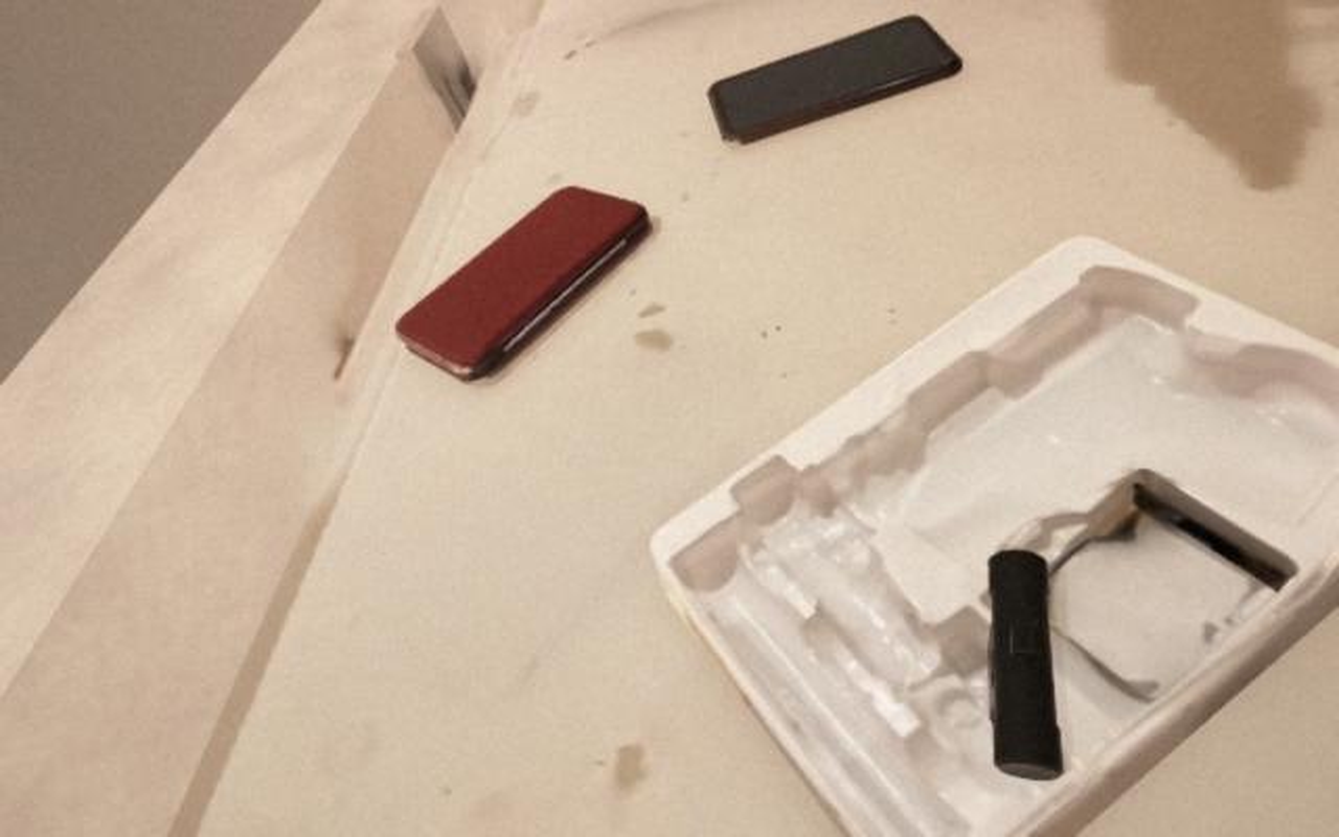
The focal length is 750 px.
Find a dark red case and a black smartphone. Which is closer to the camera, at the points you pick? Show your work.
Dark red case: pixel (528, 287), depth ≈ 43.4 cm
Black smartphone: pixel (814, 78), depth ≈ 51.4 cm
Depths: 43.4 < 51.4
Closer to the camera: dark red case
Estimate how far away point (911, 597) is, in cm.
26.1
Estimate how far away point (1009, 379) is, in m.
0.30
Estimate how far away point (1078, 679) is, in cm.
22.8
